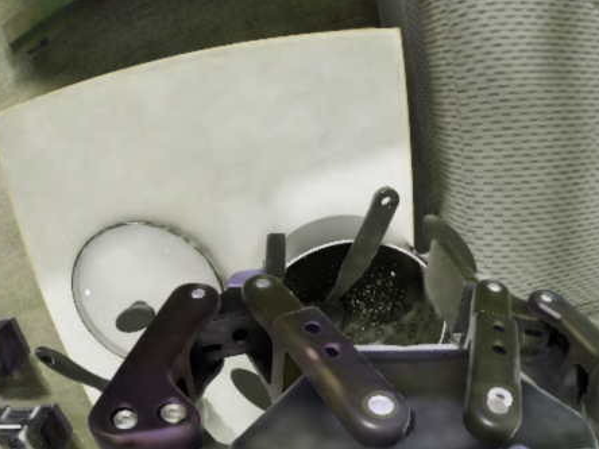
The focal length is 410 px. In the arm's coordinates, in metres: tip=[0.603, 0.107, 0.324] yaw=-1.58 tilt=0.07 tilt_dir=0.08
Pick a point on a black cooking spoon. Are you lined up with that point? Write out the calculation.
Black cooking spoon: pixel (378, 216)
Where the gripper would land: (310, 145)
Gap right in the image ≈ 0.057 m
Gap up in the image ≈ -0.044 m
Image right, in the arm's axes = (cos(yaw), sin(yaw)) = (cos(-1.58), sin(-1.58)) = (-0.009, -1.000)
Image up, in the arm's axes = (-sin(yaw), cos(yaw)) = (1.000, -0.009)
Move = gap right × image right + gap up × image up = 0.057 × (-0.009, -1.000) + (-0.044) × (1.000, -0.009) = (-0.045, -0.057) m
Target = tip + move = (0.603, 0.107) + (-0.045, -0.057) = (0.558, 0.050) m
Length of the move = √((-0.045)² + (-0.057)²) = 0.073 m
Lined up (within 0.02 m)? 0.073 ≥ 0.02, so no
